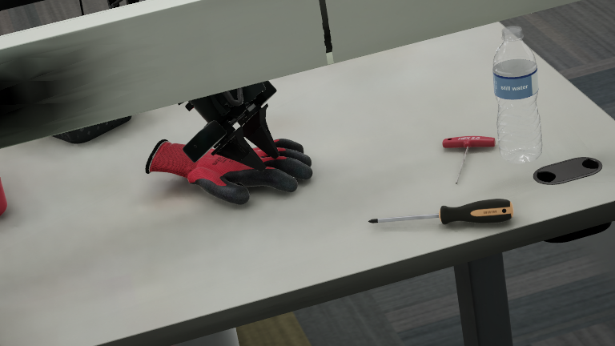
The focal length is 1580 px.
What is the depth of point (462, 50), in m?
2.686
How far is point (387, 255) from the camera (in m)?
2.100
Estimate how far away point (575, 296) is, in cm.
333.0
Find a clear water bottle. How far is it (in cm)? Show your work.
Pixel: (508, 76)
Endpoints: (513, 41), (521, 163)
Size in the image = sqrt((521 - 513)^2 + (163 - 41)^2) = 122 px
True size ≈ 18.2 cm
Depth = focal length * true size / size in the image = 1580 * 18.2 / 122 = 235.7 cm
